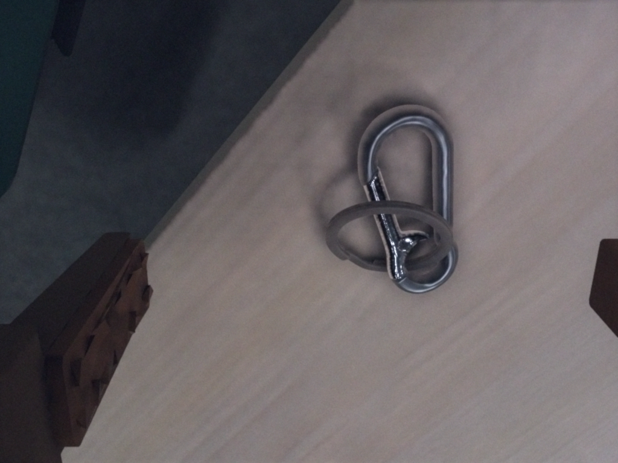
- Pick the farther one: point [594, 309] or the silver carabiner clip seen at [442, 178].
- the silver carabiner clip seen at [442, 178]
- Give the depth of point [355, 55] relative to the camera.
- ~13.5 cm
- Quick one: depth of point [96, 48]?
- ~75.2 cm
